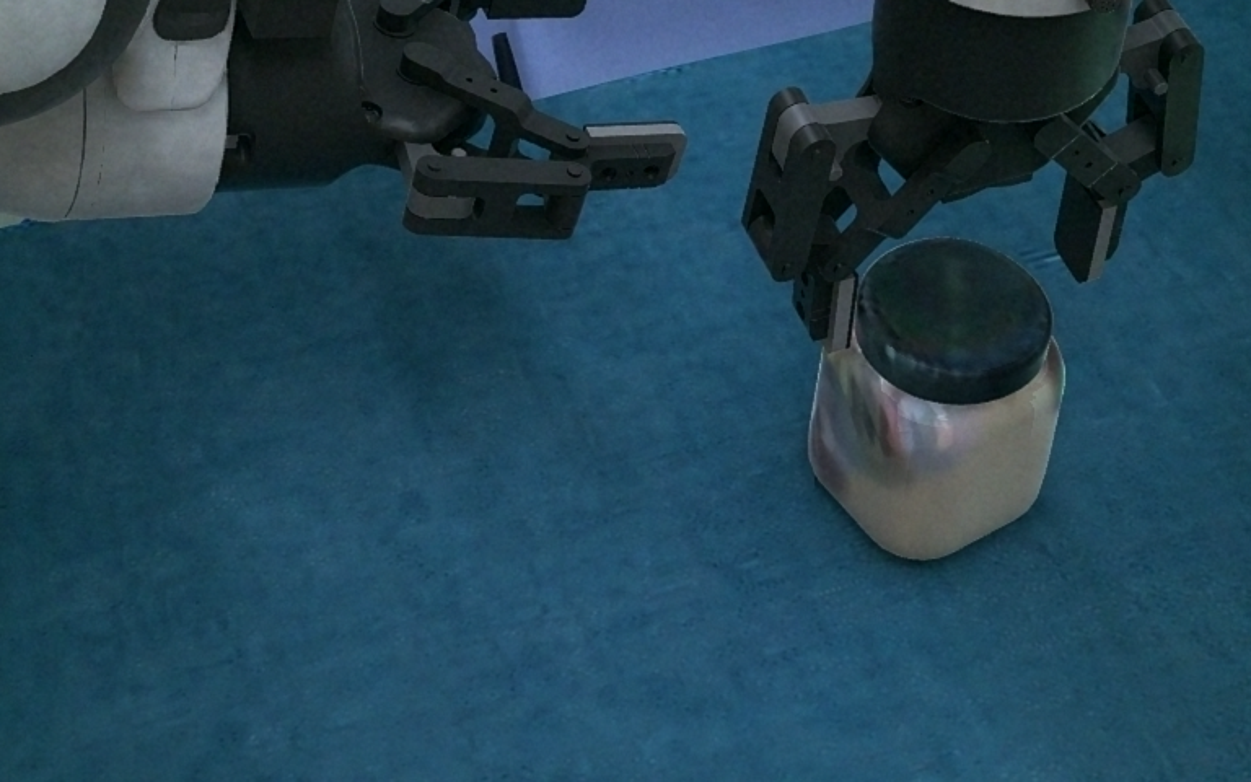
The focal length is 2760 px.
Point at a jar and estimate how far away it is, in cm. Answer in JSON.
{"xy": [984, 463], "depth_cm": 94.1}
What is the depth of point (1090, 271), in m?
0.92
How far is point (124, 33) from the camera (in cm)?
76.3
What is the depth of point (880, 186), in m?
0.86
